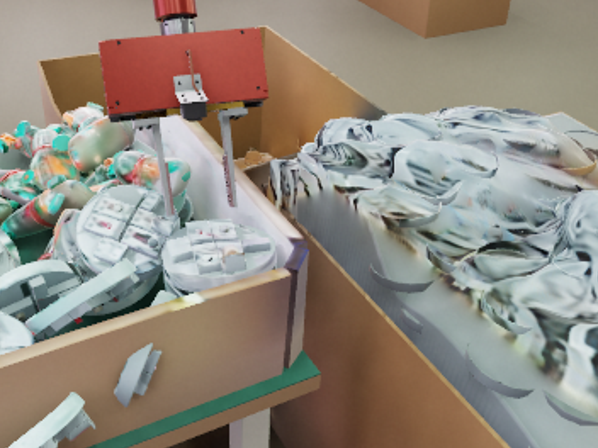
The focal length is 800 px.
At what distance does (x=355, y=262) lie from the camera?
1.24 meters

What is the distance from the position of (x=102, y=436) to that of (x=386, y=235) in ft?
1.90

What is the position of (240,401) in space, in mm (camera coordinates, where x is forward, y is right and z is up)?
(797, -58, -175)

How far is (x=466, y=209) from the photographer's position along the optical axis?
4.118ft

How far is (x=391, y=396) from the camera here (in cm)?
122.3

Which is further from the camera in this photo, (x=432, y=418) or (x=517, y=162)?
(x=517, y=162)

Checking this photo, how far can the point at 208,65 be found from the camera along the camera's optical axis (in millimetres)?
798

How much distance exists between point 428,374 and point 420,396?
52 mm

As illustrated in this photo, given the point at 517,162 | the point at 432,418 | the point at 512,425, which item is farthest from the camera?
the point at 517,162

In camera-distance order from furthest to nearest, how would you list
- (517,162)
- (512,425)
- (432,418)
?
(517,162) > (432,418) > (512,425)

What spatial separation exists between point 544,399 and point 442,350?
5.89 inches

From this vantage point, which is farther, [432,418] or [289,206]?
[289,206]

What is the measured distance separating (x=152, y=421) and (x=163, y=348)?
3.43 inches

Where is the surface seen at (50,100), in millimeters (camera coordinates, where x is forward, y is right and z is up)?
(1657, -523, 259)

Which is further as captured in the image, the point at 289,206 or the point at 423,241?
the point at 289,206

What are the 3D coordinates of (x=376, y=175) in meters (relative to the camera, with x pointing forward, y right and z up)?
(1.265, 0.123, 0.078)

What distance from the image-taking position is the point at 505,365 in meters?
1.03

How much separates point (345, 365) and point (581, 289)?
1.397ft

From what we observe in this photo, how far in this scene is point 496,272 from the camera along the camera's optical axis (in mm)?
1105

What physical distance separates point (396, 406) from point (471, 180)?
37.0 centimetres

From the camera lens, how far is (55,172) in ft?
3.36

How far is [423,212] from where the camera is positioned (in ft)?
4.01

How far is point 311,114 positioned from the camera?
1.88 meters
